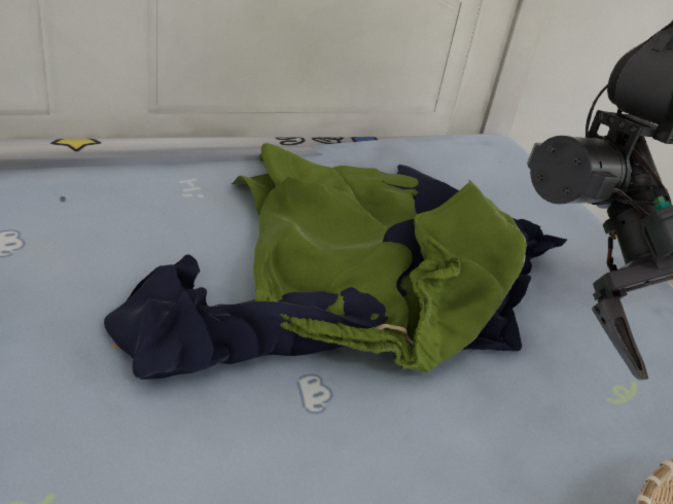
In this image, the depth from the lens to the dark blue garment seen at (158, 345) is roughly 66.9 centimetres.
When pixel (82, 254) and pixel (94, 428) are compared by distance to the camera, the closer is pixel (94, 428).
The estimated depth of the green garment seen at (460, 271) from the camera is 76.7 centimetres.
